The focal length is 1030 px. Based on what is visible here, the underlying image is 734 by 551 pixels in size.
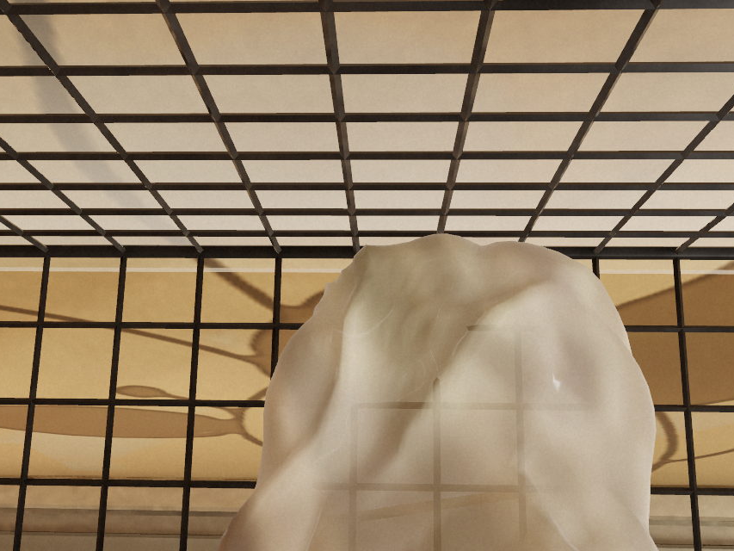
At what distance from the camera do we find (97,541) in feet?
0.388

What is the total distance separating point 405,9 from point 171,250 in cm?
7.2

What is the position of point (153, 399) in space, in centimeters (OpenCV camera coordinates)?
(-2.6, 1.5, 12.3)

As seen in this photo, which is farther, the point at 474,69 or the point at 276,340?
the point at 276,340

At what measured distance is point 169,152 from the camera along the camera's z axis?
0.296ft

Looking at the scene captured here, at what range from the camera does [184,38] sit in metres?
0.066

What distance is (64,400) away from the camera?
0.123 m

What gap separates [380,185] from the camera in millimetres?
99

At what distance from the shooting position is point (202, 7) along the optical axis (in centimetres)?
6.1

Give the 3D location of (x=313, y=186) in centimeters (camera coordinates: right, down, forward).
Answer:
(-0.5, -0.9, 9.9)

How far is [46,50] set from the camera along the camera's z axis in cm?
6.8

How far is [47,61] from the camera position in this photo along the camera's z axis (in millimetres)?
69

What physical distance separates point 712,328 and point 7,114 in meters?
0.083

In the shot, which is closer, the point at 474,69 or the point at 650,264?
the point at 474,69

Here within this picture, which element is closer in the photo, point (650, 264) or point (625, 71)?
point (625, 71)

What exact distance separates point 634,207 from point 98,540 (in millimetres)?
70

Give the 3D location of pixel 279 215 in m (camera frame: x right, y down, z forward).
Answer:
(-0.009, -0.006, 0.109)

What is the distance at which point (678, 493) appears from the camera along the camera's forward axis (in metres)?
0.118

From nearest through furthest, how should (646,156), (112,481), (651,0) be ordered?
(651,0) → (646,156) → (112,481)

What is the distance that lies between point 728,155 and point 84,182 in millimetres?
60

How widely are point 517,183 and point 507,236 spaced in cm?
1.9

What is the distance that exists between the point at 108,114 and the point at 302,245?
49 mm

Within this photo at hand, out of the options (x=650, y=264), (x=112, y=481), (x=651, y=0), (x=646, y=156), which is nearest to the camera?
(x=651, y=0)
